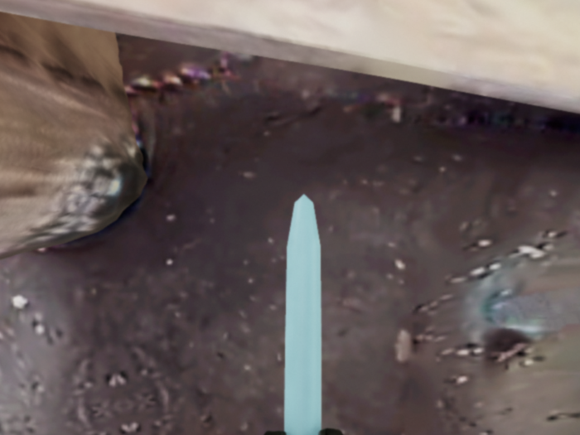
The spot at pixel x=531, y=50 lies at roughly 21.6cm from the camera.
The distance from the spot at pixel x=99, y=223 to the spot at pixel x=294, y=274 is 29.8cm.
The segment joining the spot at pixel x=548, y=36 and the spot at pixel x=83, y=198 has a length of 30.0cm.
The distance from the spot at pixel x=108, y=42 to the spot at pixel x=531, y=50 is 33.5cm.
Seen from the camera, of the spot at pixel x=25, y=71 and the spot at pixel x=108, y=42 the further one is the spot at pixel x=108, y=42.
